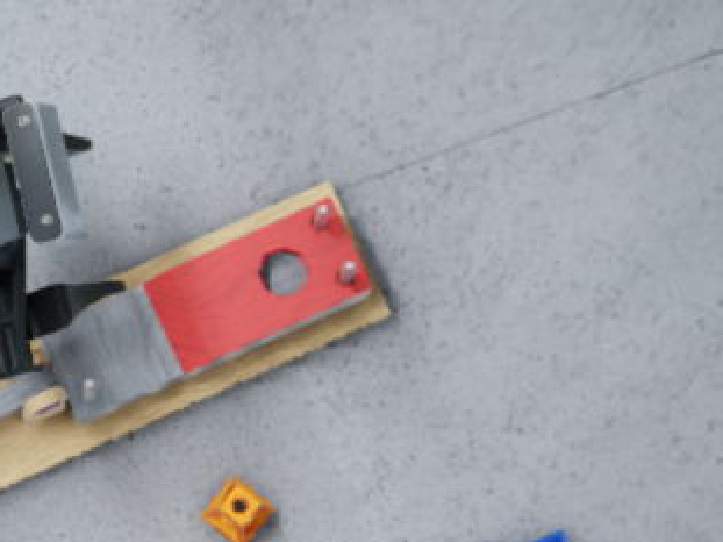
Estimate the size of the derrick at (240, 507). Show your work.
Physical size ≈ 3.0 cm
Opposite edges: (221, 533), (254, 490)
Size in pixels = sqrt((254 - 221)^2 + (533 - 490)^2) = 54 px
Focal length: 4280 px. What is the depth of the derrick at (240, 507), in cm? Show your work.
Distance = focal length * physical size / size in pixels = 4280 * 3.0 / 54 = 237.8 cm
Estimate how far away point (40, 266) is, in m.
2.437
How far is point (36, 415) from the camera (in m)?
2.384
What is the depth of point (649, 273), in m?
2.441
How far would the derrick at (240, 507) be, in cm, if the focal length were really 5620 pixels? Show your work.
Distance = focal length * physical size / size in pixels = 5620 * 3.0 / 54 = 312.2 cm
